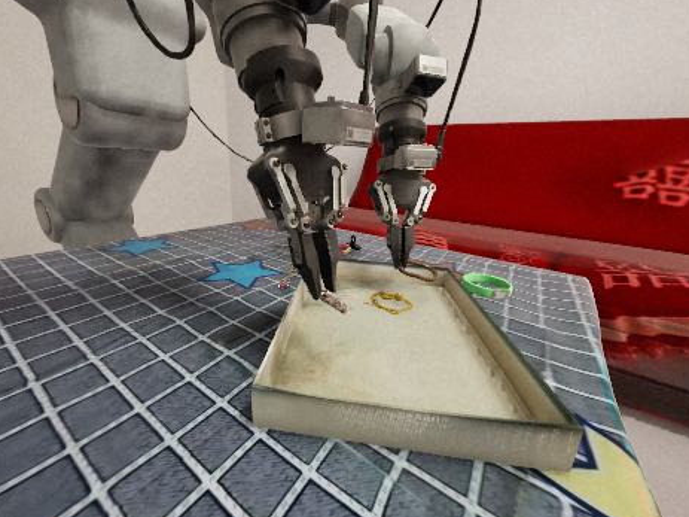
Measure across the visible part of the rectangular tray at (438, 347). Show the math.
Actual span ~ 21.7 cm
Edges: (275, 335), (539, 376)
Span in the image = sqrt((539 - 275)**2 + (376 - 335)**2) = 267 px
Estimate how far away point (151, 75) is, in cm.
54.8
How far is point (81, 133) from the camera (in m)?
0.533
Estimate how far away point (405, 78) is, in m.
0.353
